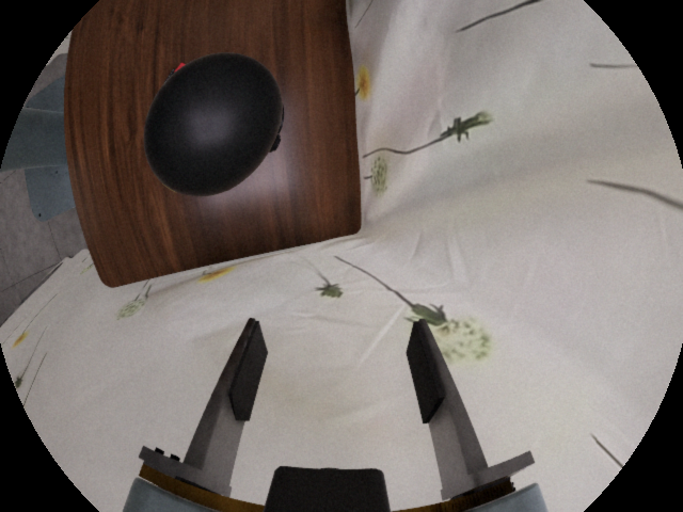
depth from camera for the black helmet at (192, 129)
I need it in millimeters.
214

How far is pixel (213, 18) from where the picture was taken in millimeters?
240

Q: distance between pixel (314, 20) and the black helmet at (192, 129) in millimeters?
353

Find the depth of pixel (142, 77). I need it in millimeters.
233

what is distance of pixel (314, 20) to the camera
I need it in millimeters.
315

